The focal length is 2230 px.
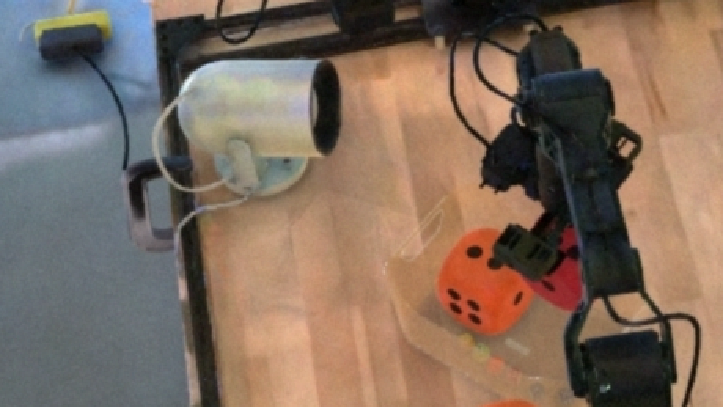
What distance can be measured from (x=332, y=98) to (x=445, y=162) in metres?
0.149

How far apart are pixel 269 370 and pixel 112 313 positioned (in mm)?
1170

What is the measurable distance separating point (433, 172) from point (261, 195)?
194mm

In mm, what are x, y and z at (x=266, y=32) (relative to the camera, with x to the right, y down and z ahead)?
(-113, -204, 2661)

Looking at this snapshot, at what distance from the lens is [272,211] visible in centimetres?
249.4

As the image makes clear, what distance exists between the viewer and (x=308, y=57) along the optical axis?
8.603 feet

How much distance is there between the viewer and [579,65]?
2.049 m

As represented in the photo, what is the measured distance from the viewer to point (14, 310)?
351.9cm

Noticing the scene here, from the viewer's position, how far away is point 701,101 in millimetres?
2531

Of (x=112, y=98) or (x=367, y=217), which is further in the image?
(x=112, y=98)

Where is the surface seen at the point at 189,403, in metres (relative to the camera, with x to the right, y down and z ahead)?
(-0.186, 0.216, 2.415)

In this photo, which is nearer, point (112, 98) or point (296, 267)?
point (296, 267)

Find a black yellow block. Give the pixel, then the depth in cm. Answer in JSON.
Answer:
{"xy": [58, 41], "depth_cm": 381.4}

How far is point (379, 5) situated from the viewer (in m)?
2.296

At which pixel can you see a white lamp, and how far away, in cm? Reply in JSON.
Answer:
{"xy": [263, 124], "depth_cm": 241.0}

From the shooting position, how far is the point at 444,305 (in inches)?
93.03

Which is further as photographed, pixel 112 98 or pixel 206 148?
pixel 112 98

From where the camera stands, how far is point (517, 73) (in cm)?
207.5

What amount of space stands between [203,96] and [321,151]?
0.142m
